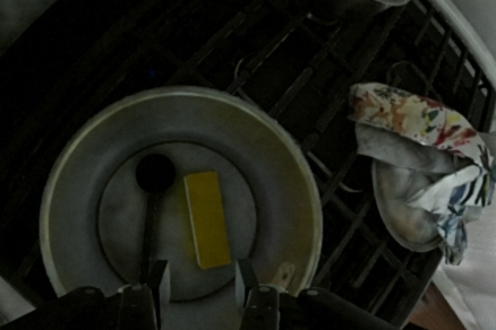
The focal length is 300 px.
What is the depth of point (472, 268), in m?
1.028
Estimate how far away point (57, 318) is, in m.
0.087
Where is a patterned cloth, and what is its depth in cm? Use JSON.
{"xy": [427, 126], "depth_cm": 25.4}
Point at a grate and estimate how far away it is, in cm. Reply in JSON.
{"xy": [105, 41], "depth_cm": 27.7}
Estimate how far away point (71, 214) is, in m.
0.216
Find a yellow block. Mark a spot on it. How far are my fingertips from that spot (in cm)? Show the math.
Where the fingertips would meet: pixel (203, 277), depth ≈ 16.1 cm
Yellow block: pixel (199, 191), depth ≈ 25.5 cm
Forward = object depth − fingertip depth = 25.5 − 16.1 = 9.4 cm
Right of the fingertips ≈ -0.5 cm
Down from the fingertips ≈ -4.9 cm
Distance = √(forward² + right² + down²) = √(9.4² + (-0.5)² + (-4.9)²) = 10.6 cm
